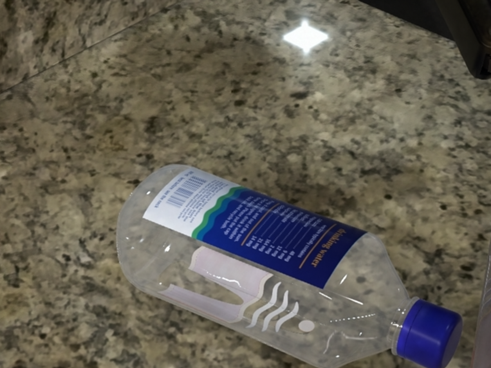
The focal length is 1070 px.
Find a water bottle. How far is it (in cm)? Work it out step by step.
Position in the image: (340, 298)
Edges: (239, 332), (289, 203)
Size in pixels = sqrt((289 - 239)**2 + (332 - 203)**2) = 138 px
Real size ~ 7.0 cm
Distance from the camera = focal length * real size / size in pixels = 1070 * 7.0 / 138 = 54.3 cm
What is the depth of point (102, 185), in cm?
66.8
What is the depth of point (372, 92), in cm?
73.5
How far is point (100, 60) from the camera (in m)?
0.780
